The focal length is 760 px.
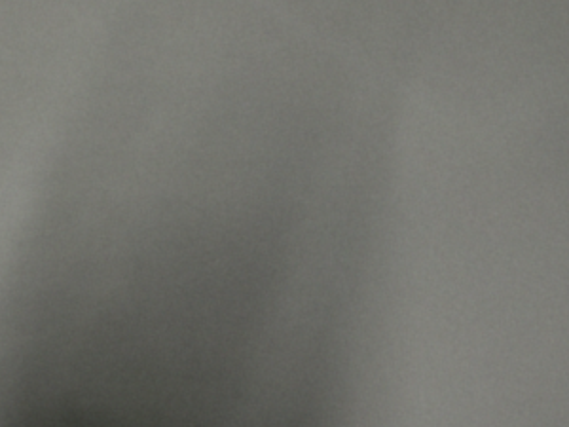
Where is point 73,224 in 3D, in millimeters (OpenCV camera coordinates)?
(-84, 5, 294)

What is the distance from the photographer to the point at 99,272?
11.39 inches

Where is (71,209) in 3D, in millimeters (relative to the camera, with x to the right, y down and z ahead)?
(-85, -2, 296)

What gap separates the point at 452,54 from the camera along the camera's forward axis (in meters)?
0.356

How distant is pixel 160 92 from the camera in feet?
1.056

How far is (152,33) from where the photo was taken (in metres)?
0.332

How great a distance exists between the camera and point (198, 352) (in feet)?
0.941

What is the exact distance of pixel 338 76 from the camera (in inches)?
13.42

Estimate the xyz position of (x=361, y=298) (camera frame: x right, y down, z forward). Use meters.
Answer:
(0.028, 0.033, 0.307)

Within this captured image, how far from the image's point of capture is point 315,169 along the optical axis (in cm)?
32.3

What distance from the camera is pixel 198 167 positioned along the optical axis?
313 mm

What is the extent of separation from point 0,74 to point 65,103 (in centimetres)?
3.1

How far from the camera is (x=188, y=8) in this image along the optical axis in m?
0.339
